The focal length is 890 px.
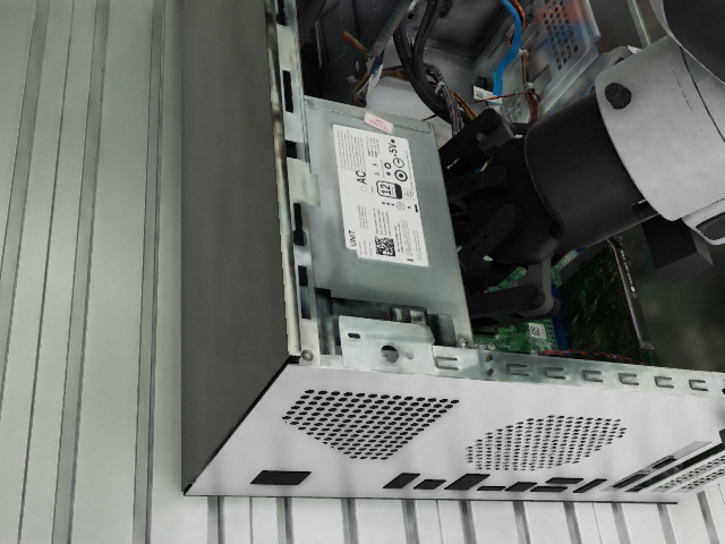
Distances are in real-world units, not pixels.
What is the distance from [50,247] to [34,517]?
0.162 m

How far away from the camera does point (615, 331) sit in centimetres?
58.1

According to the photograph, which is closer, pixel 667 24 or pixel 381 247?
pixel 667 24

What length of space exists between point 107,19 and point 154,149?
10.8 cm

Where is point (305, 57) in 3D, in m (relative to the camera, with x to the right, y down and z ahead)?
(-0.044, -0.165, 0.682)

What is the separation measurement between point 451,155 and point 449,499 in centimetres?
21.3

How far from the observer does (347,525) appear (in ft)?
1.751

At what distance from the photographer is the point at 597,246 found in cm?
61.7

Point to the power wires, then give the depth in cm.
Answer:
(458, 125), 63.8 cm

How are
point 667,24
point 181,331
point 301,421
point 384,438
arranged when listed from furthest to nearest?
point 181,331, point 384,438, point 301,421, point 667,24

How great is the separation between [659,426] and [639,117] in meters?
0.168

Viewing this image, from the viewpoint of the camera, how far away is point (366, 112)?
462 mm

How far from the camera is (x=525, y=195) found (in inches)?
19.61

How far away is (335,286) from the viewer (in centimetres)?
39.8

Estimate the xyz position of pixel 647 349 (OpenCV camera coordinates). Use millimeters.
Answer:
(184, 50, 569)

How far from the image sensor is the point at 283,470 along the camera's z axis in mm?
470

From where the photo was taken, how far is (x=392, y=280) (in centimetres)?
41.3
